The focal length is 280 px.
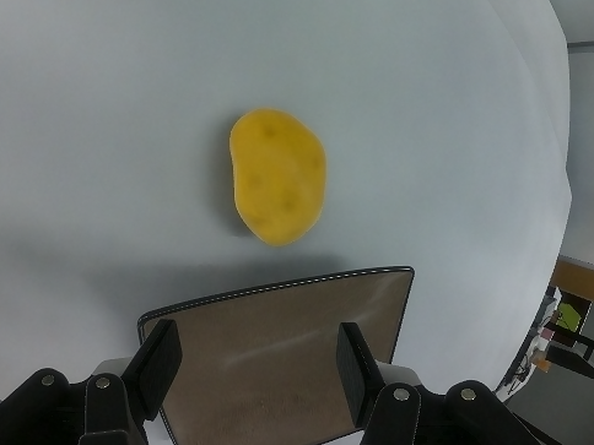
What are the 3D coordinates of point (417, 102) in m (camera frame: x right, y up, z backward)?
(0.132, 0.126, -0.268)

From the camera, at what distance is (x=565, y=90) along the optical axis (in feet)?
1.84

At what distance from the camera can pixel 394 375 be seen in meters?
0.08

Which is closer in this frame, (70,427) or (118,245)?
(70,427)

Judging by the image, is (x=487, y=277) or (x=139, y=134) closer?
(x=139, y=134)

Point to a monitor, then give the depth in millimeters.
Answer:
(556,349), 767 millimeters

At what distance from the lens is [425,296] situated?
0.34m

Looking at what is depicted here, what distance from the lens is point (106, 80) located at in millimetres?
149

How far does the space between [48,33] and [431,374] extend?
65.6 cm

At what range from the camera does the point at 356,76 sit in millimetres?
231

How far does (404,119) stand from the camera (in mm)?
264

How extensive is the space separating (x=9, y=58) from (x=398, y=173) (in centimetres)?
36.6

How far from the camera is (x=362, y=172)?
0.833ft

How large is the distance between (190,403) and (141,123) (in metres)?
0.22

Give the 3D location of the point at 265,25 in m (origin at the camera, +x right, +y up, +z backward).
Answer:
(-0.023, 0.157, -0.187)

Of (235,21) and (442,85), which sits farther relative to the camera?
(442,85)

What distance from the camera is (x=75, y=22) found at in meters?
0.12

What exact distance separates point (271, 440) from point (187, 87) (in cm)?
32.8
